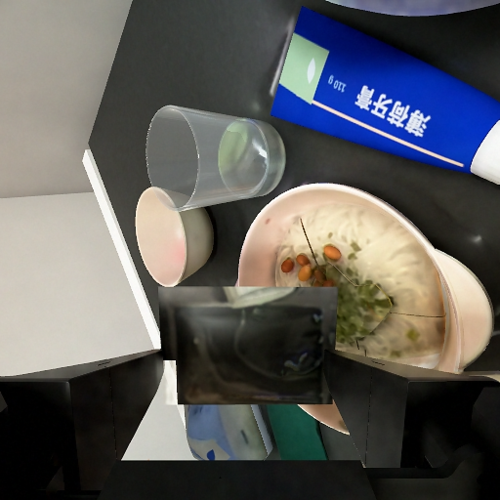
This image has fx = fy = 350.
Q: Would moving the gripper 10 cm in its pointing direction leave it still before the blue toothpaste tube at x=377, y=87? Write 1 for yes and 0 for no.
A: 0
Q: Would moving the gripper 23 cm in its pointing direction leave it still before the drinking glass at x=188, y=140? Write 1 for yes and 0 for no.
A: 0
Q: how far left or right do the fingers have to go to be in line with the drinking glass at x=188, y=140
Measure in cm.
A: left by 4.9 cm
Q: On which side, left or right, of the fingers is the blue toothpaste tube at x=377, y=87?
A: right
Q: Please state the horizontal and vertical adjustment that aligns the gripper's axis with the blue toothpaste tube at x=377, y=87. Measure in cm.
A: right by 7.6 cm and up by 13.7 cm
